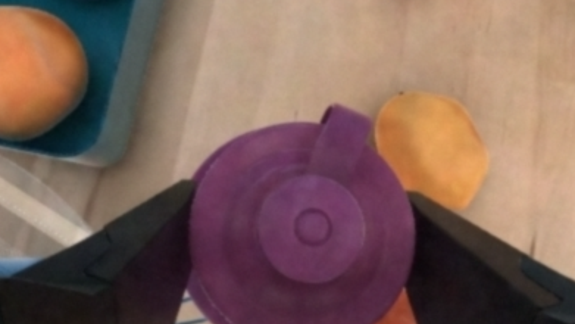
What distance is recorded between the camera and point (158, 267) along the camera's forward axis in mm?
77

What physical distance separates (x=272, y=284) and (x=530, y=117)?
295 millimetres

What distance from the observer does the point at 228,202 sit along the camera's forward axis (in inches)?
3.46

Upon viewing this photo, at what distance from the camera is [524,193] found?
30.8 cm

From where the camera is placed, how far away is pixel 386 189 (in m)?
0.092

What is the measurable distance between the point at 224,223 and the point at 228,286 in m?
0.012

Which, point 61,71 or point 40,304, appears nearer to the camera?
point 40,304

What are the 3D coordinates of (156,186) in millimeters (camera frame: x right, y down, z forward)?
(-89, 16, 289)

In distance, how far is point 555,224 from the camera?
1.001 ft

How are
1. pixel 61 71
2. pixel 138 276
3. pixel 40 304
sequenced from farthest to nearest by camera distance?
pixel 61 71 → pixel 138 276 → pixel 40 304

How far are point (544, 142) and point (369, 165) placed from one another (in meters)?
0.273

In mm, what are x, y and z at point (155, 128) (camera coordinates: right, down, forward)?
(-92, -22, 297)

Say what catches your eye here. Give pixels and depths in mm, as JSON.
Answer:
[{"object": "purple bottle", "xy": [330, 153], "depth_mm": 86}, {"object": "orange fruit", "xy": [33, 72], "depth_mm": 231}]

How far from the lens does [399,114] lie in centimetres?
26.5

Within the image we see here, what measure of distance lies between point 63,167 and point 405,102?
22.3cm

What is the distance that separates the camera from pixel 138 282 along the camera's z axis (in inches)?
2.70

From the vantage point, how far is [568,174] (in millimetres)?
313
